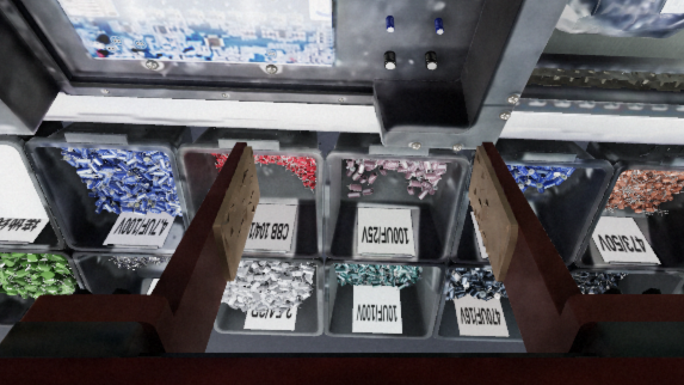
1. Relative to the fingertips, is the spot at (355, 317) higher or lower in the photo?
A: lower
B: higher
A
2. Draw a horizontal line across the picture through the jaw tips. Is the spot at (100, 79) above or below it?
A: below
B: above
B
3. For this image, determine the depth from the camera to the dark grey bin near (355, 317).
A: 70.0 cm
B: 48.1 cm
B
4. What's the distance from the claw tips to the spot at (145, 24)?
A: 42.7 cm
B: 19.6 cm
B
